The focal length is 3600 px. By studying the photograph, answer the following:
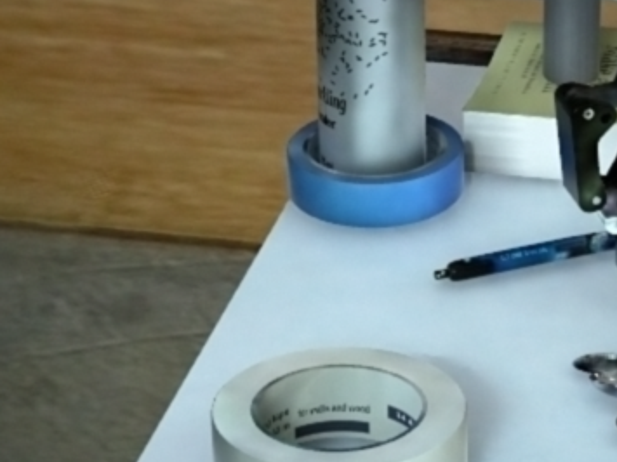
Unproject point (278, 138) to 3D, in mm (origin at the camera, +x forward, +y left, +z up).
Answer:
(2946, 24, 76)

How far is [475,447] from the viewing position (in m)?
1.674

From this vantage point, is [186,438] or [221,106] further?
[221,106]

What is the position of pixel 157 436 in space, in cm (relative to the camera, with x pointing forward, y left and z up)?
(169.0, 7.1, -9.7)

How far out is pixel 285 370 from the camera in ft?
5.461

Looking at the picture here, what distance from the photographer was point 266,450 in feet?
5.248

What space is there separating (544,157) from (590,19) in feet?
0.260

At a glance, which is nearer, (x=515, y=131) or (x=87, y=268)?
(x=515, y=131)

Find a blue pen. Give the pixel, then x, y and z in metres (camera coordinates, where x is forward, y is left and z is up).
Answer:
(471, 270), at (1.819, -0.083, -0.020)

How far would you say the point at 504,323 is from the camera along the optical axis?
5.843 feet

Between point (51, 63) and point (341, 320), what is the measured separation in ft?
4.382

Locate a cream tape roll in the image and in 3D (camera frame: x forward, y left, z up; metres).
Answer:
[367,379], at (1.667, -0.027, -0.069)

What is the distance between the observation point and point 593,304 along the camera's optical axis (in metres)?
1.797

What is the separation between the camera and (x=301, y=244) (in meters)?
1.864

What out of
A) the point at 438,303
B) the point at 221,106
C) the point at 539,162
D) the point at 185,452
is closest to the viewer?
the point at 185,452

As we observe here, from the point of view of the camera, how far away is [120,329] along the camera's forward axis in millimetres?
2630

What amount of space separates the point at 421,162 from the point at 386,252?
0.213ft

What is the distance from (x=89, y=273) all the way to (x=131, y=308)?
66 millimetres

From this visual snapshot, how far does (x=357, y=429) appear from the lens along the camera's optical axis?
5.514 feet
